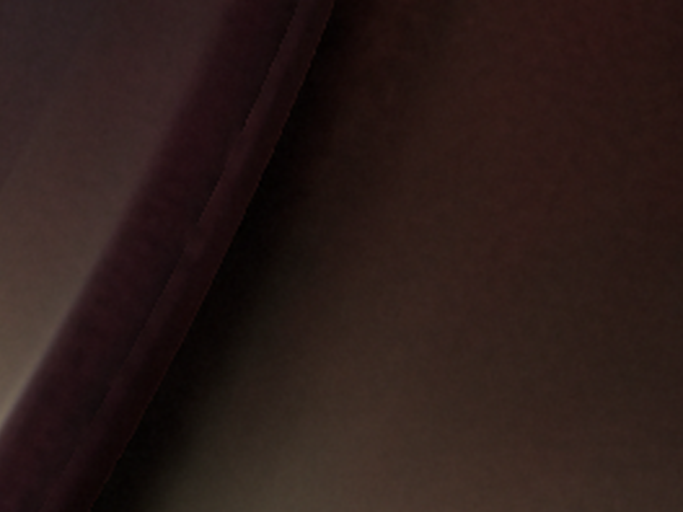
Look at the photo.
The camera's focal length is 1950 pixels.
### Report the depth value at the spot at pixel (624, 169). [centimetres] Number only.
30.2

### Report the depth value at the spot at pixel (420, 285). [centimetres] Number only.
29.4

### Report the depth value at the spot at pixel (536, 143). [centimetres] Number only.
30.4

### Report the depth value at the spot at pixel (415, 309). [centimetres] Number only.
29.2

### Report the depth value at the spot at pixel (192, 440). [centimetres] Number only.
28.3

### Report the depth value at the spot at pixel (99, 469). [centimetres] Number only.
24.5

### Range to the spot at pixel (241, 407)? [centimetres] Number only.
28.5

